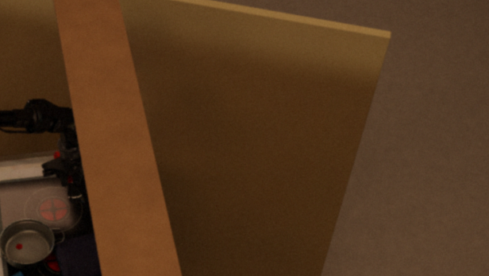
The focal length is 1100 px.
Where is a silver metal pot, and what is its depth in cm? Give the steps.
Position in the image: (14, 234)
Endpoints: (6, 226), (48, 259)
Size in pixels = sqrt((48 - 6)^2 + (259 - 226)^2) = 53 px
Actual size ≈ 9.9 cm
Distance from the camera = focal length * actual size / size in pixels = 1100 * 9.9 / 53 = 205.5 cm
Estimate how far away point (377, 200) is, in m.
2.96
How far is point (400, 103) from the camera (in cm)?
317.1
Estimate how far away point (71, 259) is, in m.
1.97
